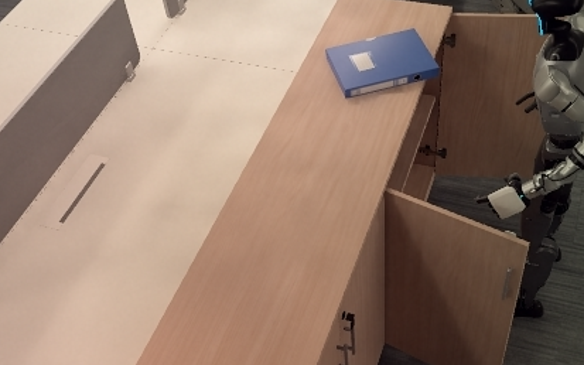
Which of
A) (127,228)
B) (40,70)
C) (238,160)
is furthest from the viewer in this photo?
(40,70)

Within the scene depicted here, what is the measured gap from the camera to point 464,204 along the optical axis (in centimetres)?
323.5

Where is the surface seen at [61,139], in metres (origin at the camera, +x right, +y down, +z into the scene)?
(-0.750, -0.140, 2.477)

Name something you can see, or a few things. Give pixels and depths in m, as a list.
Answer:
- blue folder (359, 74): 2.434 m
- cabinet door (477, 283): 2.220 m

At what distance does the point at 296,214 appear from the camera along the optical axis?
210.6cm

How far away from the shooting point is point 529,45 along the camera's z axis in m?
2.758

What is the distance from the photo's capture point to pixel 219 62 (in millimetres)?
2830

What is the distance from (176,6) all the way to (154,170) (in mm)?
858

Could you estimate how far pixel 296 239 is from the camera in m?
2.045

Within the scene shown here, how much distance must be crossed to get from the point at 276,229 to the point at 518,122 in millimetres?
1397

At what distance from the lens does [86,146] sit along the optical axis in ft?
8.466

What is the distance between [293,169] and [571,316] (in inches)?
51.69

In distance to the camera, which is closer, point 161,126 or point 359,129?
point 359,129

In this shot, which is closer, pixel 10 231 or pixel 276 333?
pixel 276 333

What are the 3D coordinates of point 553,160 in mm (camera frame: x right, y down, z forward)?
(828, -69, 2392)

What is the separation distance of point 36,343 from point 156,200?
1.854 ft

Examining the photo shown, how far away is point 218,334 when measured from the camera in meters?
1.863

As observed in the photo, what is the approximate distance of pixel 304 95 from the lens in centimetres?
244.8
